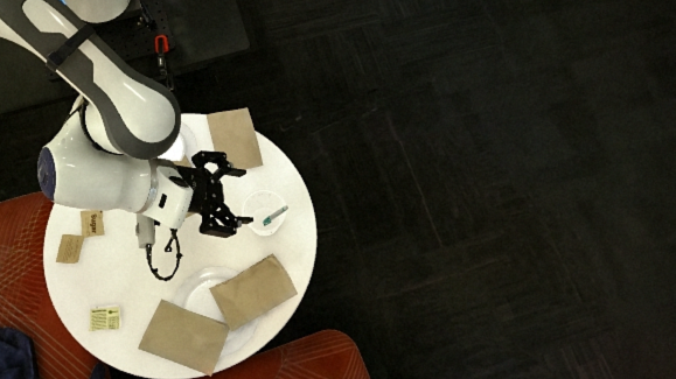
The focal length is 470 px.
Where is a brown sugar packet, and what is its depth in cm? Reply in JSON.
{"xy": [89, 226], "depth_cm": 104.9}
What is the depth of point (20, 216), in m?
1.335
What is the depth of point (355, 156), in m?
1.910
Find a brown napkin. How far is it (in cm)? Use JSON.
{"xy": [242, 141], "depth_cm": 113.7}
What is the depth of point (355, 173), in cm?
188.8
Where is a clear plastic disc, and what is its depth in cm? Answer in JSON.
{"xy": [190, 299], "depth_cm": 100.2}
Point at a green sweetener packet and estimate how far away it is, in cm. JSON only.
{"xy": [105, 318], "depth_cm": 98.9}
